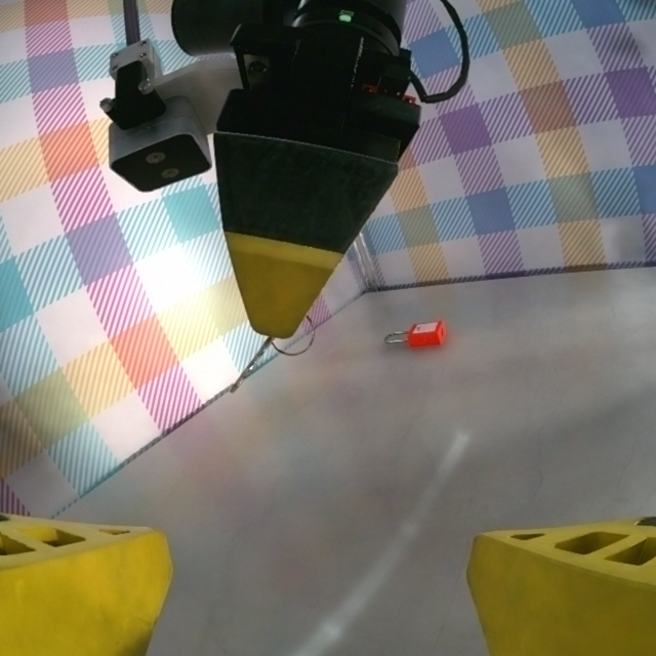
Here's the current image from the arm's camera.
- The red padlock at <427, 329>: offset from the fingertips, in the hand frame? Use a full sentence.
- Expressed in the hand's own frame, the displacement to the red padlock is 136 millimetres right, 51 millimetres up and 382 millimetres forward.
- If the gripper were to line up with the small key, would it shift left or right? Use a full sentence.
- To line up with the small key, the gripper must shift left.
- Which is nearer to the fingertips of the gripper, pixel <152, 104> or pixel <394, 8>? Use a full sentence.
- Relative to the fingertips, the closer of pixel <152, 104> and pixel <394, 8> is pixel <152, 104>.
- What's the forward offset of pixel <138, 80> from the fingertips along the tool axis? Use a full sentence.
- Along the tool axis, pixel <138, 80> sits beyond the tool tip by 34 millimetres.
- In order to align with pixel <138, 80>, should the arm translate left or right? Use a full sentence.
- Relative to the end effector, pixel <138, 80> falls on the left.
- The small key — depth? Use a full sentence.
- From where the picture was taken, the small key is about 129 millimetres away.
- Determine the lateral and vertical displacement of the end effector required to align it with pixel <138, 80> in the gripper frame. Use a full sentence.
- Aligning the claw with pixel <138, 80> in gripper coordinates takes 73 millimetres left and 150 millimetres up.
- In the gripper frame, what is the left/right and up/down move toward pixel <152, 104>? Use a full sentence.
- The sideways and vertical offset from the gripper's axis to pixel <152, 104> is 68 millimetres left and 140 millimetres up.
